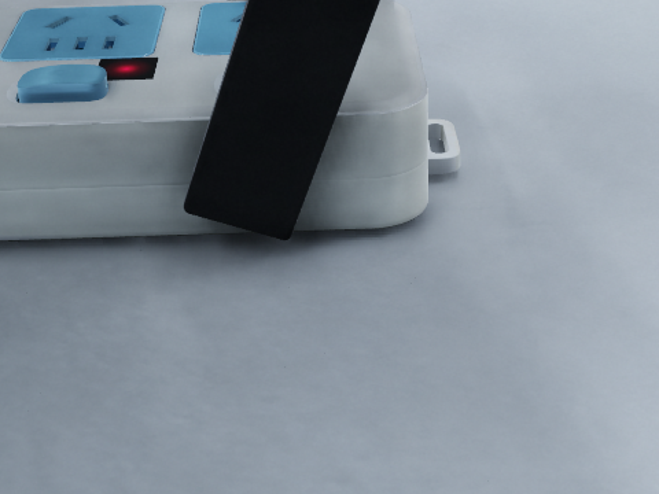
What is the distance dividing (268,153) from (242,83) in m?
0.015

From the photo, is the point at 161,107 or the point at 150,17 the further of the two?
the point at 150,17

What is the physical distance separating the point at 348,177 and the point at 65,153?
55 mm

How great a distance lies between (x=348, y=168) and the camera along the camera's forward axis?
0.843 ft

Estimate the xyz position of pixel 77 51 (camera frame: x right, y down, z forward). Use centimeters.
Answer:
(-5.4, -4.2, 28.2)

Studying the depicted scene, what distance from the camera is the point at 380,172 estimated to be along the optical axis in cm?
25.8

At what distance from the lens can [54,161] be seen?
0.255 m

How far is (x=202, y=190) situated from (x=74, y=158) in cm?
2.7

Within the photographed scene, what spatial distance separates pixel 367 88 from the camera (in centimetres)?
26.0

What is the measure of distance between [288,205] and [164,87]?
0.037 m

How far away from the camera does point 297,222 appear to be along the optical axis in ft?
0.862

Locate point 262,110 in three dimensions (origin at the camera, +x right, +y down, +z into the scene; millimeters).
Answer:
(-12, -25, 240)

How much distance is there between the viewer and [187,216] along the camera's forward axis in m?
0.261

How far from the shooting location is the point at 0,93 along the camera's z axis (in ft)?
0.861

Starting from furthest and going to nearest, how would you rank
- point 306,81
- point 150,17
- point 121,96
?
point 150,17 → point 121,96 → point 306,81

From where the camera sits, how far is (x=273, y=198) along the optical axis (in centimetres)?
25.1

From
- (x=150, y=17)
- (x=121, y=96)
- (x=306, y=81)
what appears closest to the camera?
(x=306, y=81)

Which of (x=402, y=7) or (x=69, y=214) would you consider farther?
(x=402, y=7)

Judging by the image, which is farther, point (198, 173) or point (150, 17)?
point (150, 17)

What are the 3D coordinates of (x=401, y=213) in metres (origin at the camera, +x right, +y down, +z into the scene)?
(0.015, -0.007, 0.264)

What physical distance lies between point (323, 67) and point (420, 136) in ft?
0.108

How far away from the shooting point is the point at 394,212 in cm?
26.3
